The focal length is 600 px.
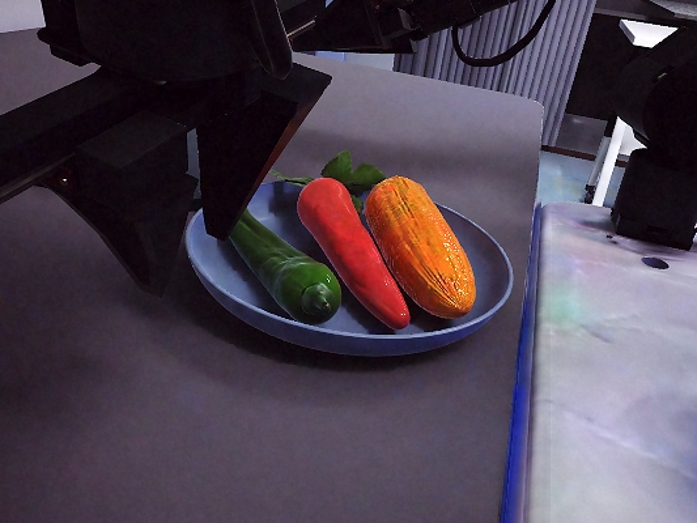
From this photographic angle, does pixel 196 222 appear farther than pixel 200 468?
Yes

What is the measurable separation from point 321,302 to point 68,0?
0.531ft

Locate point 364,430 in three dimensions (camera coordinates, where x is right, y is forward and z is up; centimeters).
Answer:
(0.7, 27.2, -7.6)

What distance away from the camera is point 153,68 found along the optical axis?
170mm

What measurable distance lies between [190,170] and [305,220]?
0.490ft

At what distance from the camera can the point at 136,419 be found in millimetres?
260

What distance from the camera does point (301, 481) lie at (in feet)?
0.797

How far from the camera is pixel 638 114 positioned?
0.445m

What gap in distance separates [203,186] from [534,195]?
38.7 centimetres

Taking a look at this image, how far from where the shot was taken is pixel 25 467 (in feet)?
0.756

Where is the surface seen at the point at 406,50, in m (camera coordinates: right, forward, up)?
(0.047, 0.497, 0.173)

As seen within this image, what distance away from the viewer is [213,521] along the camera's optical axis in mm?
222

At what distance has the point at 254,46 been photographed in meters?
0.174

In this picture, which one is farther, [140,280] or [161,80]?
[140,280]

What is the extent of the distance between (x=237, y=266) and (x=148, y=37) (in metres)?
0.219

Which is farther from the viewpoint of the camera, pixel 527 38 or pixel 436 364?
pixel 527 38

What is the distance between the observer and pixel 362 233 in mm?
366
